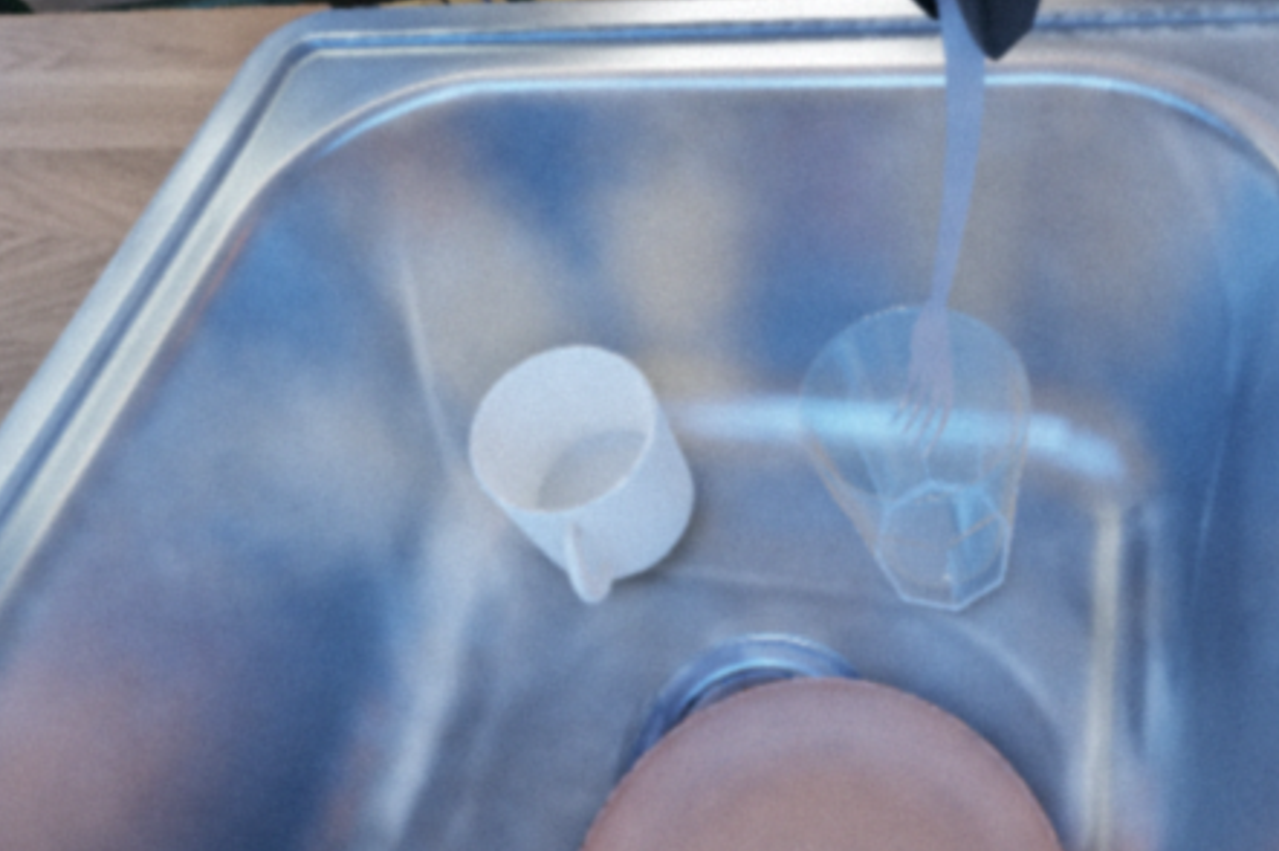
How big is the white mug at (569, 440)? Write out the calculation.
Physical size ≈ 10.8 cm
Endpoints: (508, 373), (669, 549)
Size in pixels = √((669 − 508)² + (549 − 373)²) = 239 px
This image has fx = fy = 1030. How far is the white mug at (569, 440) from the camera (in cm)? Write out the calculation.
Depth = focal length × physical size ÷ size in pixels = 1030 × 10.8 ÷ 239 = 46.5 cm
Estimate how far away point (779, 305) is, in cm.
46.1
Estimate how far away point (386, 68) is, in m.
0.41
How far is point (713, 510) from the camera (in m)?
0.50
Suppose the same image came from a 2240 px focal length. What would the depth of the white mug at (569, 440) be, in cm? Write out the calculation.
Depth = focal length × physical size ÷ size in pixels = 2240 × 10.8 ÷ 239 = 101.2 cm
